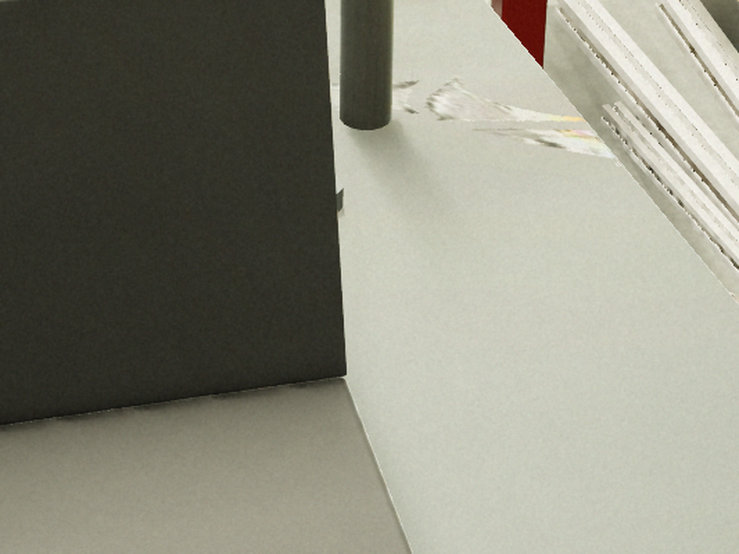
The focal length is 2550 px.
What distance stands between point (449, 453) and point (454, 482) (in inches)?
0.94

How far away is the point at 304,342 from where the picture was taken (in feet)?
4.489

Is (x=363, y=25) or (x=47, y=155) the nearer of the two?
(x=47, y=155)

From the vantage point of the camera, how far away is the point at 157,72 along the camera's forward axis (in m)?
1.297

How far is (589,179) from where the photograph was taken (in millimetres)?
1577

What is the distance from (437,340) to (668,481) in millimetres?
171

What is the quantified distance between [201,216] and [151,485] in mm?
142

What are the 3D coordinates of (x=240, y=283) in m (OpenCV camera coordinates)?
(-0.068, 0.003, 1.348)

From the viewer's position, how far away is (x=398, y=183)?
1571mm

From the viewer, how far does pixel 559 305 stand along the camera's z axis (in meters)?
1.470

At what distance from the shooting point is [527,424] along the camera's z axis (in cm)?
138.2

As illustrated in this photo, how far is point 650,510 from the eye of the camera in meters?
1.325

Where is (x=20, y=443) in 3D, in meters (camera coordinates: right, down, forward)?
(-0.183, 0.087, 1.335)

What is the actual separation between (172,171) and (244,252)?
2.39 inches

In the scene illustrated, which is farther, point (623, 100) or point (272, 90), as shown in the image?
point (623, 100)

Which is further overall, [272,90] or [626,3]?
[626,3]

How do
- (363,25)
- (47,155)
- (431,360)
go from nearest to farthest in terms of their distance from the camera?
(47,155) < (431,360) < (363,25)

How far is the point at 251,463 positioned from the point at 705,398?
0.853ft

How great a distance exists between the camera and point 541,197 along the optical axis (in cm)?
156.0

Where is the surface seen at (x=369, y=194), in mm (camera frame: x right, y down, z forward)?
(0, -51, 1561)

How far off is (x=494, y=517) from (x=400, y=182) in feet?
1.035

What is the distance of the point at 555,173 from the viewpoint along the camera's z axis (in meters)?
1.582

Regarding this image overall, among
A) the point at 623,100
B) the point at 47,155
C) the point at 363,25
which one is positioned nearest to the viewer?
the point at 47,155
